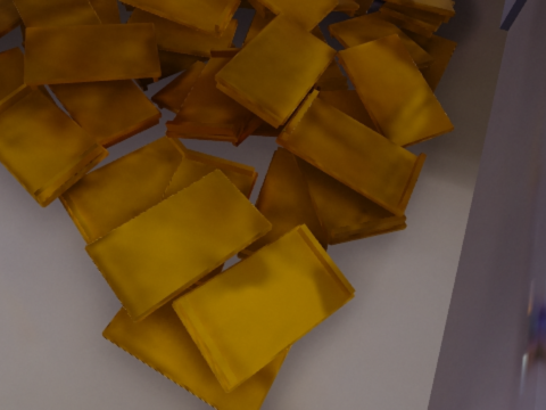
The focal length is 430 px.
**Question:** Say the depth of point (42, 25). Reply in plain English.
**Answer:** 132mm.

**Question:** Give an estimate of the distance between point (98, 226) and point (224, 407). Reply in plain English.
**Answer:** Approximately 56mm.

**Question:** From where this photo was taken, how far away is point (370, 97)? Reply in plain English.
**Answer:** Maybe 133mm.

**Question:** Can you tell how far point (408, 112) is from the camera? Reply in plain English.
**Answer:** Around 132mm.

